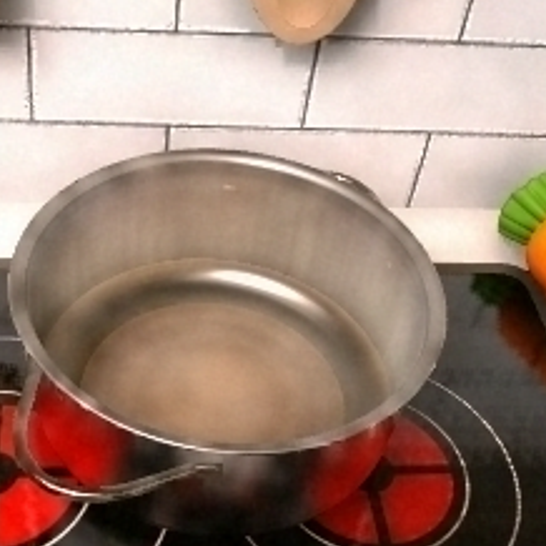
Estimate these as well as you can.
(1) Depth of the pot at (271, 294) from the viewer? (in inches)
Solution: 13.4 in
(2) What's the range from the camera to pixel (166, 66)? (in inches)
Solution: 13.3 in
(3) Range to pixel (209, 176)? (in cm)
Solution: 31.5 cm
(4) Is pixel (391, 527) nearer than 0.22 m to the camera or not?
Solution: no
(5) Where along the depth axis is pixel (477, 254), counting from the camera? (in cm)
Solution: 38.0 cm
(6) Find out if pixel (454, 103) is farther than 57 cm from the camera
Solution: no
